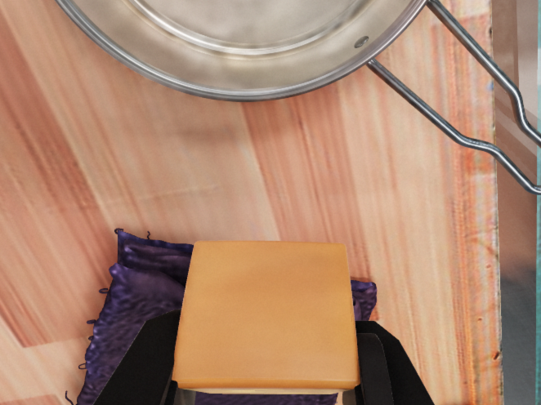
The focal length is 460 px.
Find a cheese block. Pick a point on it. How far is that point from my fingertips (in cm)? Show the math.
Where the fingertips would meet: at (268, 354), depth ≈ 11.2 cm
Cheese block: at (308, 336), depth ≈ 9.6 cm
Forward = object depth - fingertip depth = 9.6 - 11.2 = -1.6 cm
Right of the fingertips ≈ 0.9 cm
Down from the fingertips ≈ -1.1 cm
Straight-line distance = √(forward² + right² + down²) = √((-1.6)² + 0.9² + (-1.1)²) = 2.1 cm
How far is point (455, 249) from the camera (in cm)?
17.6
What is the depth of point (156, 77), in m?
0.11
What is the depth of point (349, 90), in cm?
14.6
